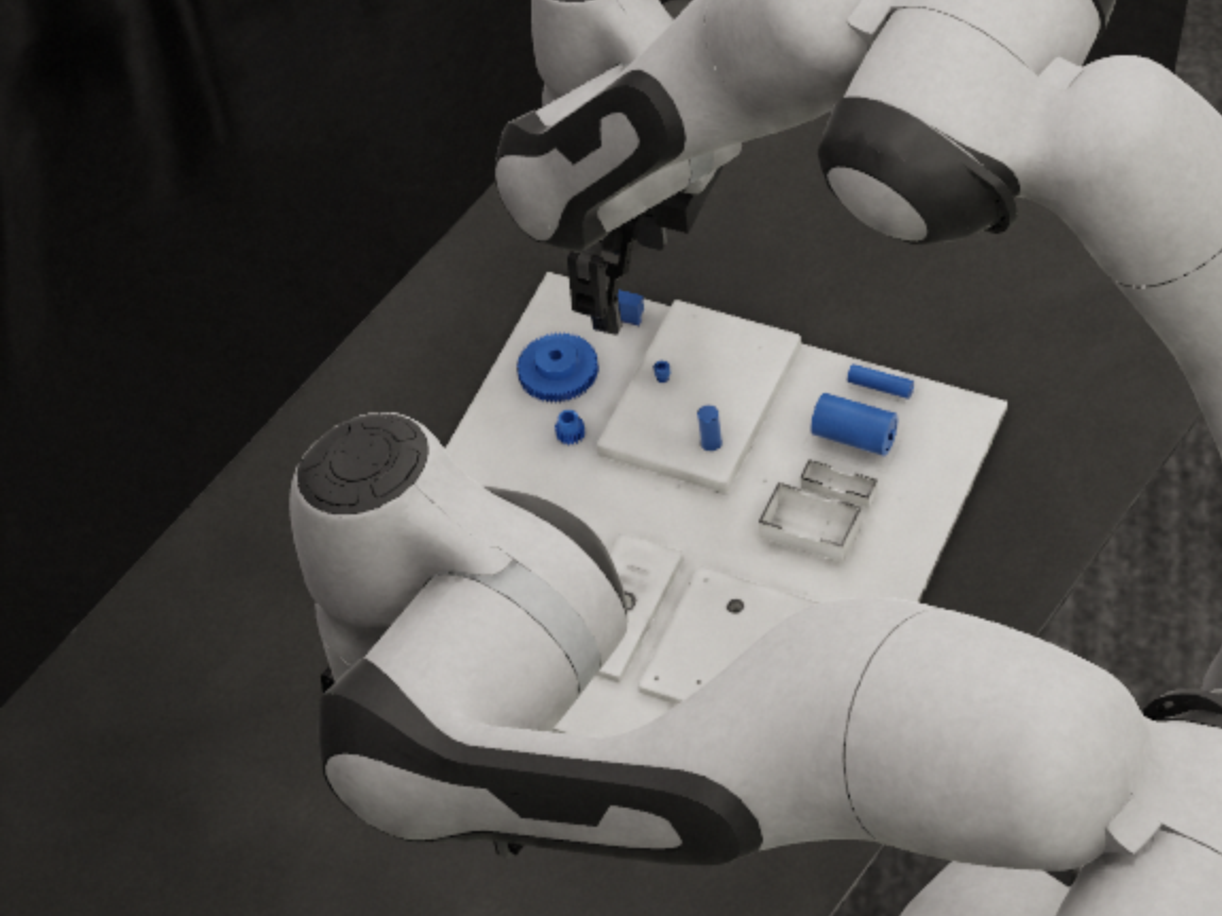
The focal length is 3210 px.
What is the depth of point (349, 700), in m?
1.558
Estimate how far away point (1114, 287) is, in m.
2.492
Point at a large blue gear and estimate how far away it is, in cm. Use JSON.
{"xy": [555, 362], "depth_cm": 245.1}
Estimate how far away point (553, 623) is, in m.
1.591
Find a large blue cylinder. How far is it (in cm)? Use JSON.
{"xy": [842, 417], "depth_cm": 238.3}
